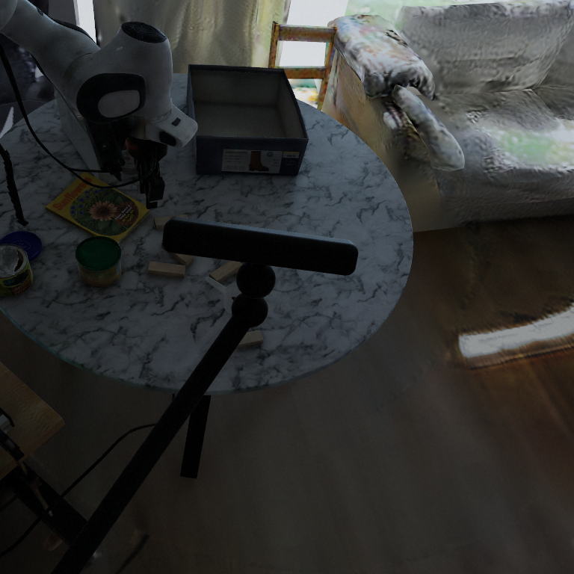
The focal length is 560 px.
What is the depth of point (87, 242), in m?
1.123
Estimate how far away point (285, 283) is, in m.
1.230
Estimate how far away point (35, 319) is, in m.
1.072
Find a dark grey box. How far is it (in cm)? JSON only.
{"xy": [220, 102], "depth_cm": 158.3}
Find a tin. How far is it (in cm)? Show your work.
Position in the image: (101, 281)
Edges: (79, 275), (121, 273)
Size in the image = sqrt((121 - 79)^2 + (275 - 273)^2) = 42 px
Real size ≈ 8.1 cm
Depth = focal length * real size / size in the image = 560 * 8.1 / 42 = 108.0 cm
